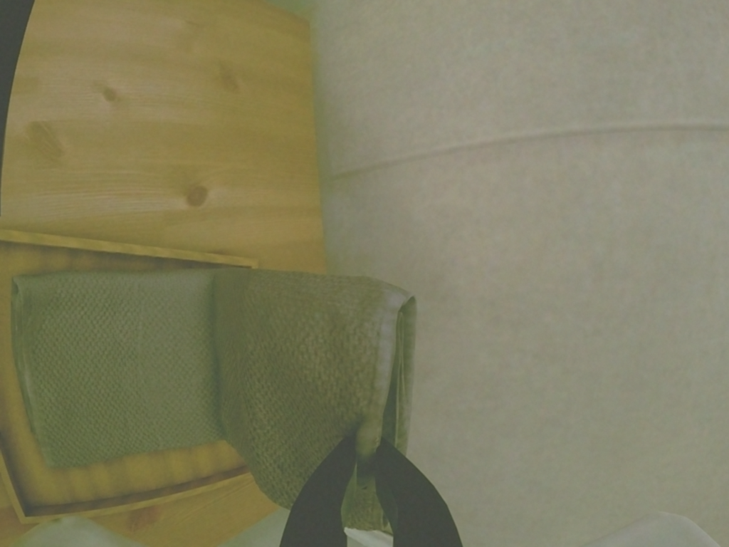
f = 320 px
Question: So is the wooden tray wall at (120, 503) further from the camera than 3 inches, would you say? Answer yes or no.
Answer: Yes

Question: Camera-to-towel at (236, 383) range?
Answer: The depth is 8.6 inches.

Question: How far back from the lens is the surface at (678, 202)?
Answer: Maybe 8.2 inches.

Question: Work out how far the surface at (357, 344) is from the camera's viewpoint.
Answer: About 6.0 inches from the camera.

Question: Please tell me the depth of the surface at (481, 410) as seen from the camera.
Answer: It's 14.9 inches away.

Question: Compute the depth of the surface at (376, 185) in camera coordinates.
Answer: 17.3 inches.

